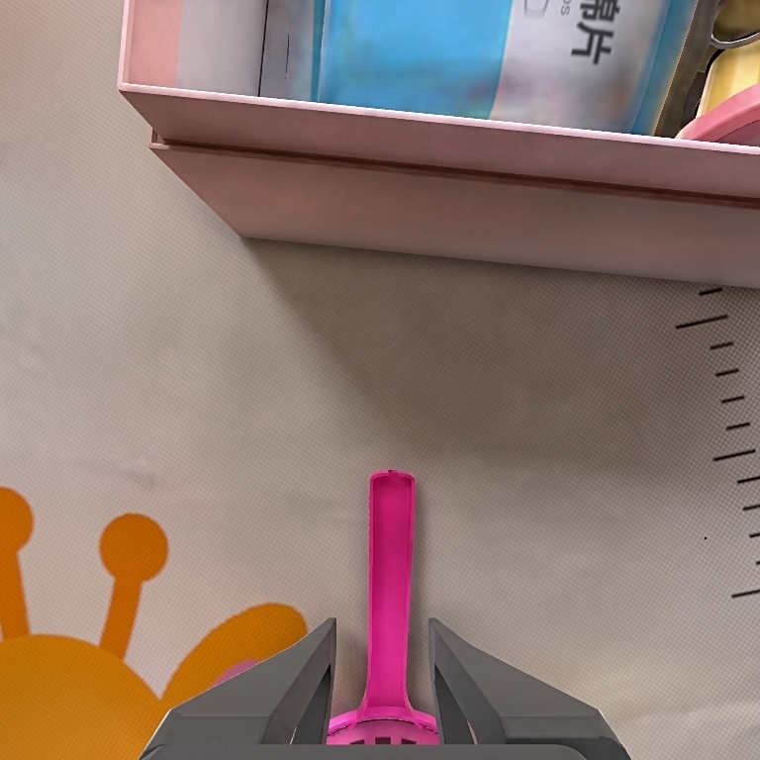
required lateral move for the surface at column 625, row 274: right
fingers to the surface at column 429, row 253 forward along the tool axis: 0.6 centimeters
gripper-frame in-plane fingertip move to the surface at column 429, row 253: 1.7 centimeters to the right, 13.4 centimeters up
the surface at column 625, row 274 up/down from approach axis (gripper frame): 12.7 centimeters up
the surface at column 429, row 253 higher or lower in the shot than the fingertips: higher
